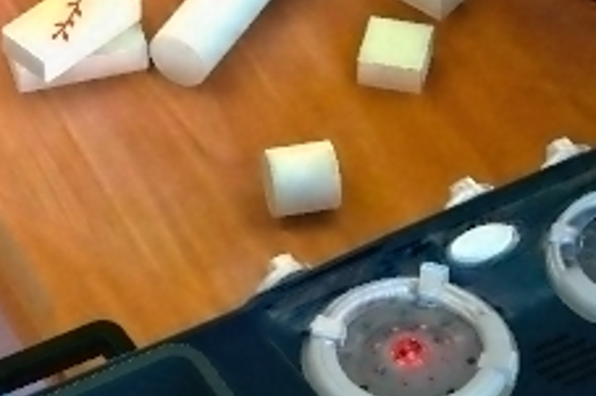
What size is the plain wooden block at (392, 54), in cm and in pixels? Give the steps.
Physical size ≈ 3.2 cm
Opposite edges: (359, 49), (430, 60)
Size in the image = √((430 − 359)² + (60 − 49)²) = 72 px
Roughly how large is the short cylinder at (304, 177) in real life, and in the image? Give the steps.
Physical size ≈ 3.4 cm
Opposite edges: (263, 184), (338, 173)
Size in the image = √((338 − 263)² + (184 − 173)²) = 76 px
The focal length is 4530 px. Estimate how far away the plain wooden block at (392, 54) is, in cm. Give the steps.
Distance from the camera = focal length × physical size / size in the image = 4530 × 3.2 / 72 = 201.3 cm
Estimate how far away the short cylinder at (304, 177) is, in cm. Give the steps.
Distance from the camera = focal length × physical size / size in the image = 4530 × 3.4 / 76 = 202.7 cm
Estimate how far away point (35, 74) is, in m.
2.05
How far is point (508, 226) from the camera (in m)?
1.93
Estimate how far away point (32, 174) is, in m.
2.03
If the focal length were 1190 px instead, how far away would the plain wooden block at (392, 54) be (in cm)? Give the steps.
Distance from the camera = focal length × physical size / size in the image = 1190 × 3.2 / 72 = 52.9 cm
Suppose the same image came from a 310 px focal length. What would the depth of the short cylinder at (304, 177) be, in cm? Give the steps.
Distance from the camera = focal length × physical size / size in the image = 310 × 3.4 / 76 = 13.9 cm
